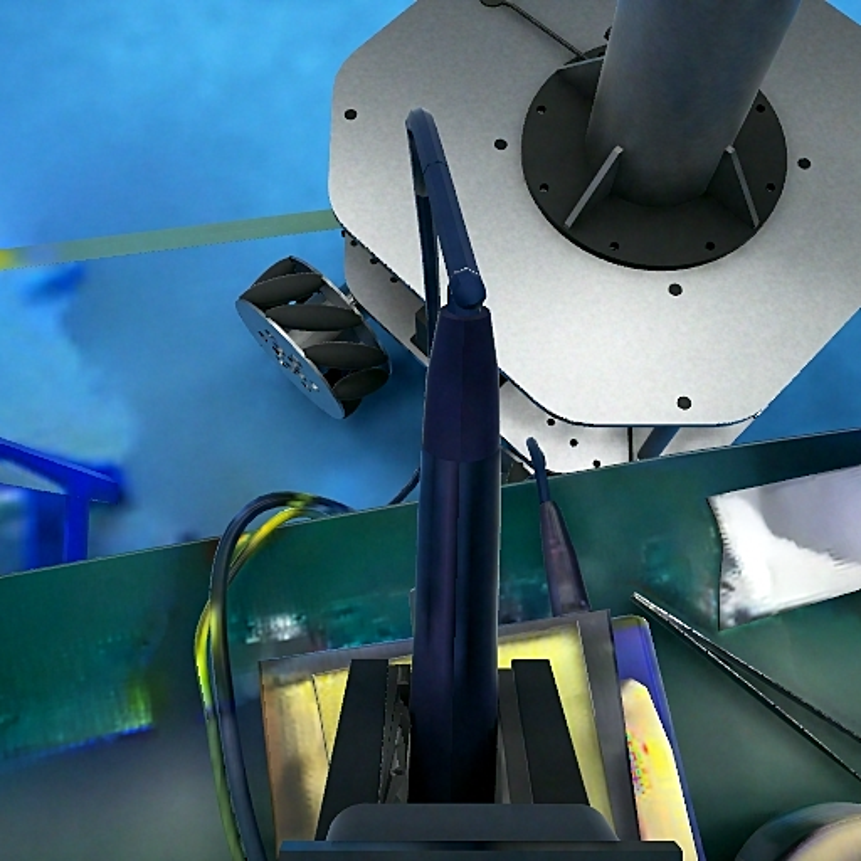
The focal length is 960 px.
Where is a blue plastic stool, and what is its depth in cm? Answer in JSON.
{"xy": [49, 471], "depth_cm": 98.3}
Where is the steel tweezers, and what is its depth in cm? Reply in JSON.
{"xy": [676, 626], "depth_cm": 35.8}
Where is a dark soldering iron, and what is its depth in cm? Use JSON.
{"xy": [454, 582], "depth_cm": 13.4}
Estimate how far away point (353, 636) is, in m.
0.361
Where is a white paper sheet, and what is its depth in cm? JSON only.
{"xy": [784, 572], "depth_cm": 36.5}
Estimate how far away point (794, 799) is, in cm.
34.2
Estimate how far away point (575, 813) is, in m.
0.078
